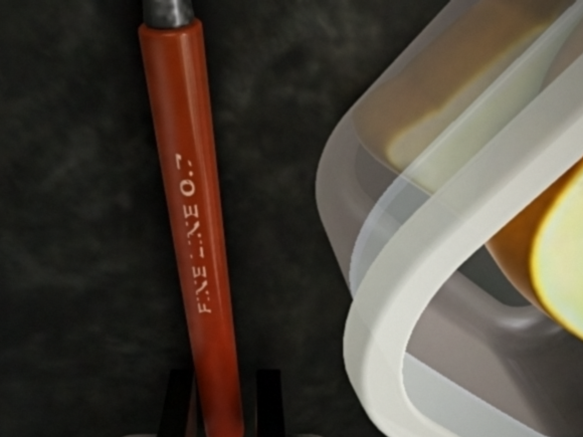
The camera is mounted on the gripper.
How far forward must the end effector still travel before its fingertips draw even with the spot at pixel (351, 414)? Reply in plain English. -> The spot at pixel (351, 414): 2.1 centimeters.
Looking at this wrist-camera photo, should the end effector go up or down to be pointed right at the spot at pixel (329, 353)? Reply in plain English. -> Up from the camera's view.
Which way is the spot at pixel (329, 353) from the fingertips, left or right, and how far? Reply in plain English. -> Close to 3.2 centimeters right.
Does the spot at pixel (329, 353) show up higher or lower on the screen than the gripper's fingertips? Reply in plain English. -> The spot at pixel (329, 353) is higher in the picture.
